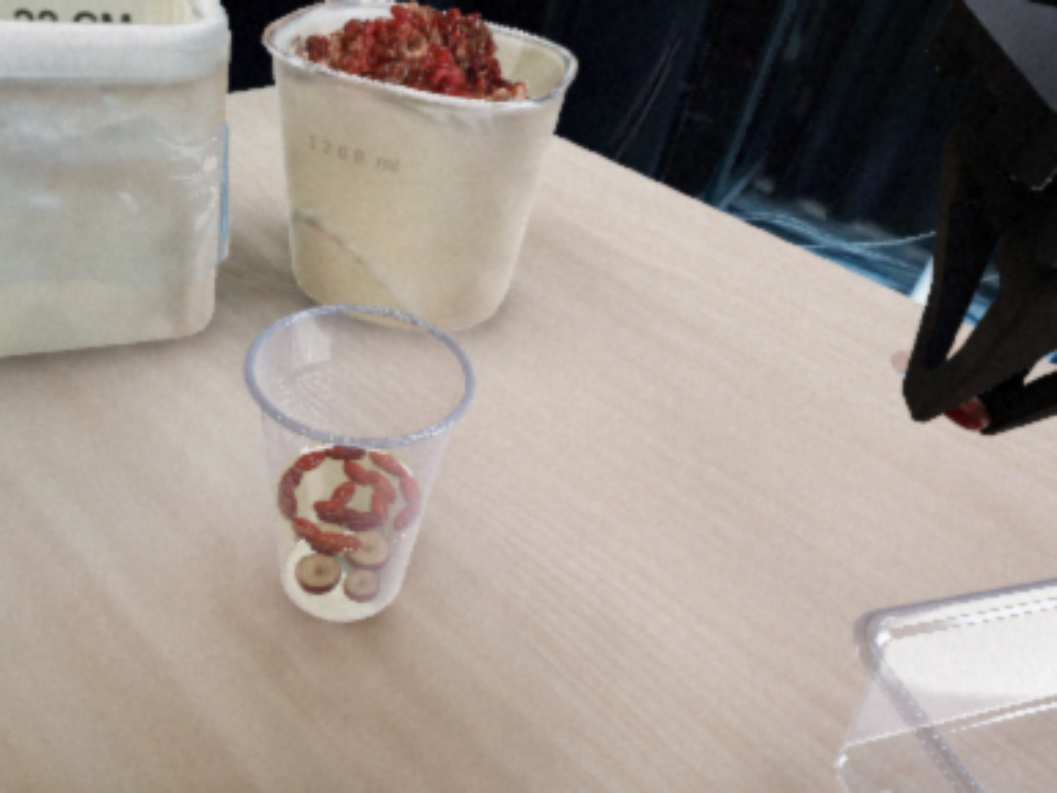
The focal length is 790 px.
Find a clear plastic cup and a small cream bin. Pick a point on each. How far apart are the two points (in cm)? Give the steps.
Clear plastic cup: pixel (359, 510), depth ≈ 23.8 cm
Small cream bin: pixel (425, 205), depth ≈ 37.6 cm
Offset across the image ≈ 12.6 cm
Depth offset = 37.6 − 23.8 = 13.8 cm
Distance = √(offset across the image² + depth offset²) = √(12.6² + 13.8²) = 18.7 cm
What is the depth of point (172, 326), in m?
0.387
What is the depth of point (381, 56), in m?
0.376
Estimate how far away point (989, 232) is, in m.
0.212
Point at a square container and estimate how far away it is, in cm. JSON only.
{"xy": [70, 210], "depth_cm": 32.7}
